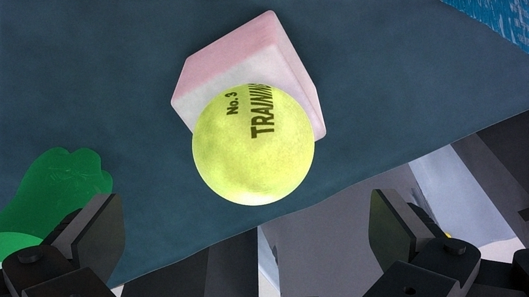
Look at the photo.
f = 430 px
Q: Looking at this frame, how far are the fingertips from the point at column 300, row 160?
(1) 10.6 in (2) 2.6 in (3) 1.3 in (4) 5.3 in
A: (2)
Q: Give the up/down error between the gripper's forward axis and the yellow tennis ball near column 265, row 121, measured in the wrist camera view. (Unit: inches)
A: up by 0.7 in
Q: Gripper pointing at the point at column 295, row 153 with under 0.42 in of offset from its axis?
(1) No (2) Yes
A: (1)
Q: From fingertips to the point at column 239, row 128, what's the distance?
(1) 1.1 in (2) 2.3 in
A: (2)
